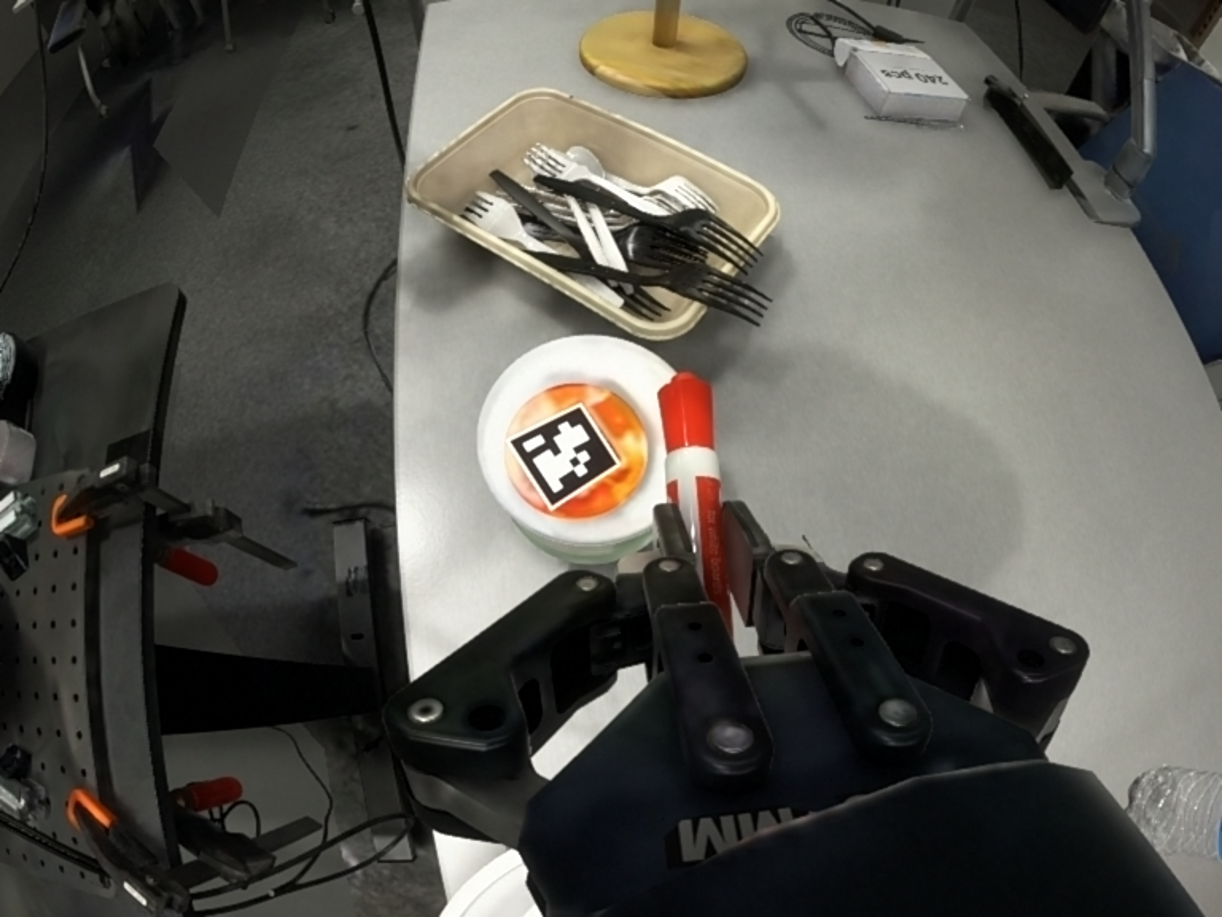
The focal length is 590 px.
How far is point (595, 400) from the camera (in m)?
0.262
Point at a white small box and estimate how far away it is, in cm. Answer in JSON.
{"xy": [907, 91], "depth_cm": 44.0}
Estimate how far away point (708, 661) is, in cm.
9.0
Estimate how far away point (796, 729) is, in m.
0.080
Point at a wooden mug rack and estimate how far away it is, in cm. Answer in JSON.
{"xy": [654, 51], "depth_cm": 46.5}
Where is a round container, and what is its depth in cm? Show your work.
Pixel: (583, 456)
Edges: (502, 452), (647, 452)
Size in pixels = 647 - 502 = 145 px
Actual size ≈ 6.3 cm
Distance = focal length × actual size / size in pixels = 590 × 6.3 / 145 = 25.6 cm
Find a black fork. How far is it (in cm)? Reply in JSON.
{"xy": [681, 279], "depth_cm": 31.7}
